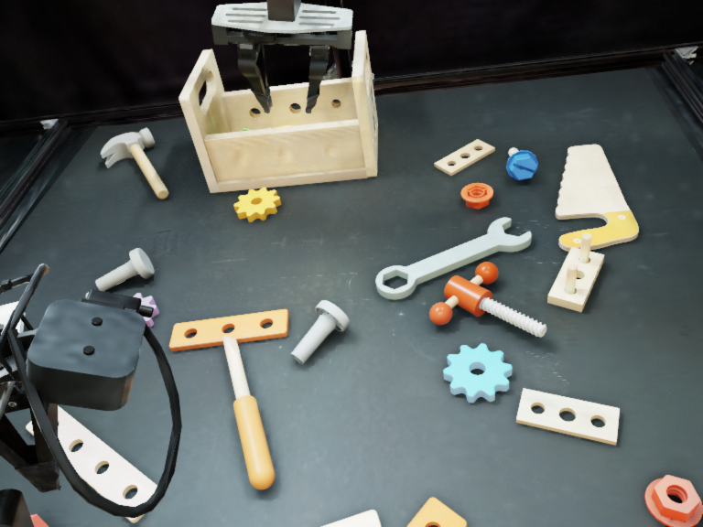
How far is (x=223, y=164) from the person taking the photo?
74.2cm

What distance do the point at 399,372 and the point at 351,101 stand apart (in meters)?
0.41

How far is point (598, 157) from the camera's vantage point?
27.39 inches

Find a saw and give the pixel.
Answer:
(588, 179)

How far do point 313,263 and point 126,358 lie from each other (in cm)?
35.4

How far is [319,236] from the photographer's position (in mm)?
674

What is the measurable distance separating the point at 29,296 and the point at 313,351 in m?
0.27

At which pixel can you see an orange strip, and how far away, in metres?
(243, 325), 0.582 metres

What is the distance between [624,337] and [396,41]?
526mm

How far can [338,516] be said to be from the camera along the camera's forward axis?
439mm

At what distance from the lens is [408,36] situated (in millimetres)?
853

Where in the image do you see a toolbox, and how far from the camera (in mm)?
(354, 145), 717 mm

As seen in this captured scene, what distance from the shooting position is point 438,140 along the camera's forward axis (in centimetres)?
78.2

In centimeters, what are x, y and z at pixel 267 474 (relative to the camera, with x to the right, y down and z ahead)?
(-6.1, 15.3, 45.3)

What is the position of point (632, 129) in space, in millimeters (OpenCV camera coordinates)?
(333, -159, 738)

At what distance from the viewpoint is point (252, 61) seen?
2.249 ft

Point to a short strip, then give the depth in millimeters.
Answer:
[589, 408], 468 millimeters

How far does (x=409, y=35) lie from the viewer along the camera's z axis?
2.795 ft

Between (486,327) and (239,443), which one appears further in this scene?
(486,327)

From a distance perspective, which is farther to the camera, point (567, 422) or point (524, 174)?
point (524, 174)

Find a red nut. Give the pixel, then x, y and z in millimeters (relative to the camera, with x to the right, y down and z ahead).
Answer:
(655, 492), at (198, 149, 407)

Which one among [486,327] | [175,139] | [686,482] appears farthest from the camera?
[175,139]

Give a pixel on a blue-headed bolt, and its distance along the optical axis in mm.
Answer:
[525,170], 680 mm
